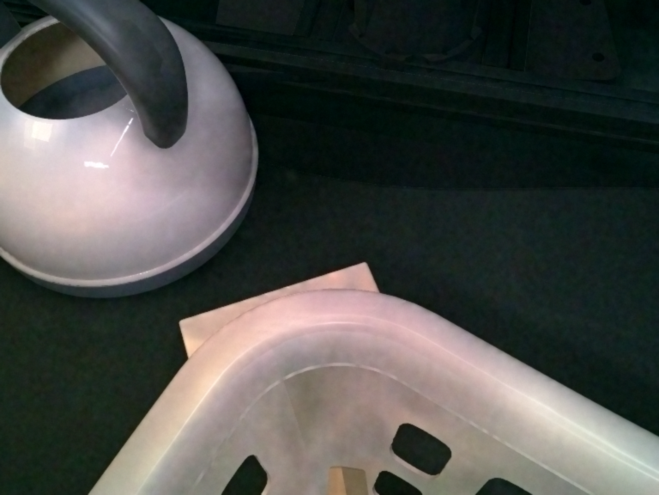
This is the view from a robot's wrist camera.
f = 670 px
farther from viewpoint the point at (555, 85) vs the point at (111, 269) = the point at (555, 85)
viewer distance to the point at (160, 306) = 0.27 m
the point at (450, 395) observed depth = 0.14 m
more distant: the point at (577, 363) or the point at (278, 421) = the point at (577, 363)
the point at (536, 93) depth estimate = 0.31 m
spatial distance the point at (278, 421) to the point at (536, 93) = 0.22 m
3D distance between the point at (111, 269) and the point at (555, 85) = 0.21 m
